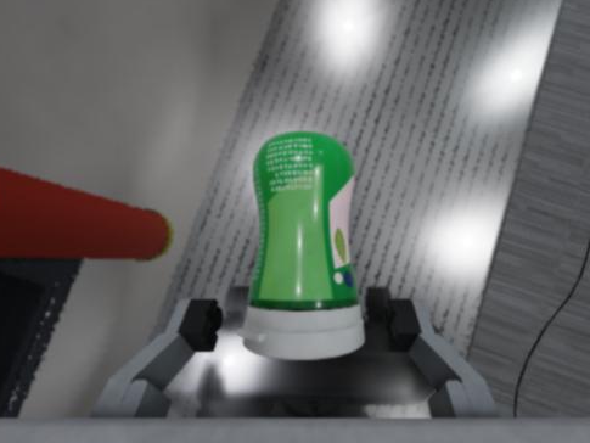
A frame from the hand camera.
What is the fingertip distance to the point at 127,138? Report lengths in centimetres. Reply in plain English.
The point at 127,138 lies roughly 14.3 centimetres from the fingertips.
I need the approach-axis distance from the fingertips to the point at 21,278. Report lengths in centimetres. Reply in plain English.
Along where the gripper points, the separation between its tips and the point at 21,278 is 2.5 centimetres.
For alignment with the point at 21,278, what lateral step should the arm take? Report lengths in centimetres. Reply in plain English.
Laterally, the point at 21,278 lies away from the gripper tips by 16.2 centimetres to the left.
